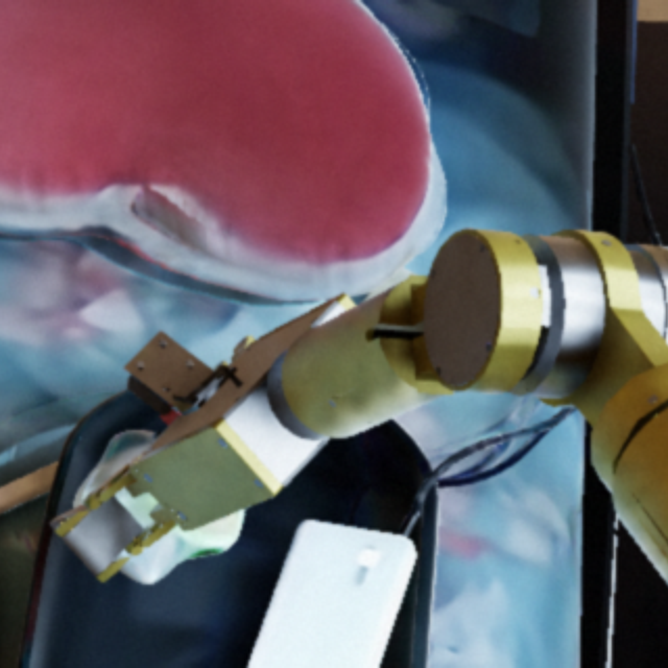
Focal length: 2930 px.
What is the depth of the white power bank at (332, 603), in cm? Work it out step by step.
Physical size ≈ 6.2 cm
Edge pixels: (278, 585), (392, 624)
Apparent size = √((392 - 278)² + (624 - 585)²) = 120 px
Depth = focal length × physical size / apparent size = 2930 × 6.2 / 120 = 151.4 cm
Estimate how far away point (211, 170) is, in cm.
161.5
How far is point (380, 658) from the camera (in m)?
1.417
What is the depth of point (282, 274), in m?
1.611
